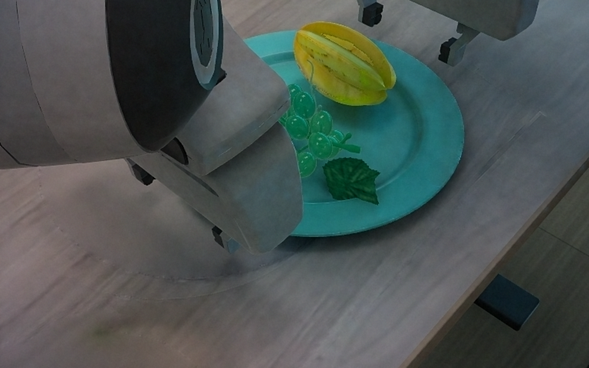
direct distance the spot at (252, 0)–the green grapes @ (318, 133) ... 10.8 inches
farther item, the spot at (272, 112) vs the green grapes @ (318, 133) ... the green grapes @ (318, 133)
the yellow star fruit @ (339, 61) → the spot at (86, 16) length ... 13.3 inches
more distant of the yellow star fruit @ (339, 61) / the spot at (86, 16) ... the yellow star fruit @ (339, 61)
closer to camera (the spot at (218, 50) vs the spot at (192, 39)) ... the spot at (192, 39)
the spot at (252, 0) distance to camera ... 27.2 inches
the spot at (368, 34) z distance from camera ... 25.6 inches
